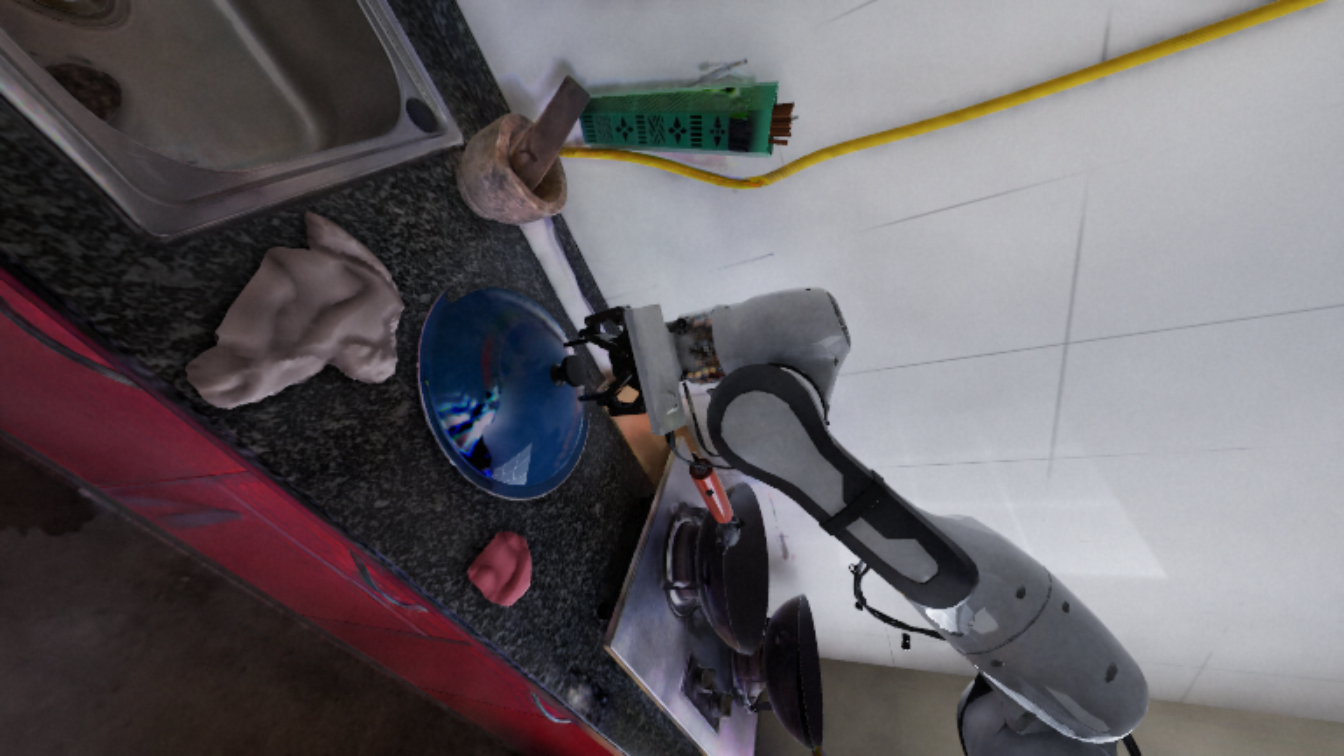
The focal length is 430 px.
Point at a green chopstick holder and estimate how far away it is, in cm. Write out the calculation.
Location: (679, 119)
Edges: (583, 132), (792, 117)
Span in pixels = sqrt((792 - 583)**2 + (132 - 117)**2) = 210 px
True span ~ 27.3 cm
Depth = focal length * true span / span in pixels = 430 * 27.3 / 210 = 55.9 cm
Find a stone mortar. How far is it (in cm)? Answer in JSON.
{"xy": [487, 172], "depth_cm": 52.4}
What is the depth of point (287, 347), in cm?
36.0
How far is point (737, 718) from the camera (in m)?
0.957
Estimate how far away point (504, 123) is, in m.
0.519
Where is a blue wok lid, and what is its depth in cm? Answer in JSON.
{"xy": [483, 352], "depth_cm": 53.1}
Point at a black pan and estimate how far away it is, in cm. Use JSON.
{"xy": [781, 655], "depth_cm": 93.2}
